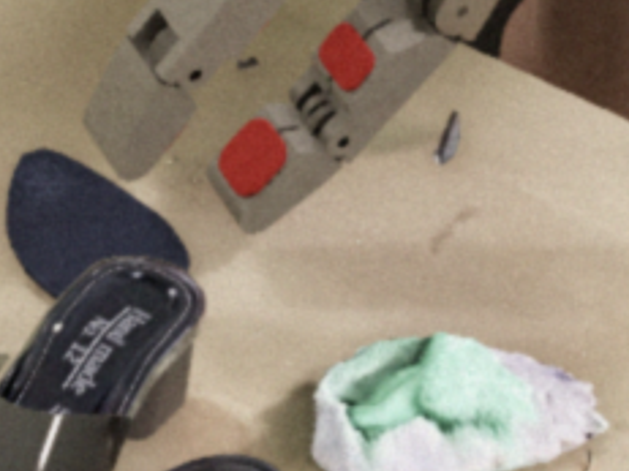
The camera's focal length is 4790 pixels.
Straight-line distance, point (x=129, y=80) to the black heeled sandal seen at (x=126, y=377): thirteen centimetres.
Straight-line distance, point (x=347, y=93) to point (x=404, y=72): three centimetres.
Straight-line distance, point (x=589, y=28) to point (x=148, y=401): sixty-three centimetres.
Straight-line distance, point (x=113, y=355) to point (x=246, y=140): fifteen centimetres.
Judging by eye, point (x=589, y=28) is two hundred fifty-seven centimetres from the camera.
The picture puts point (x=404, y=72) at a depth of two hundred six centimetres.
The picture puts the black heeled sandal seen at (x=126, y=377) at a depth of one hundred ninety-six centimetres.
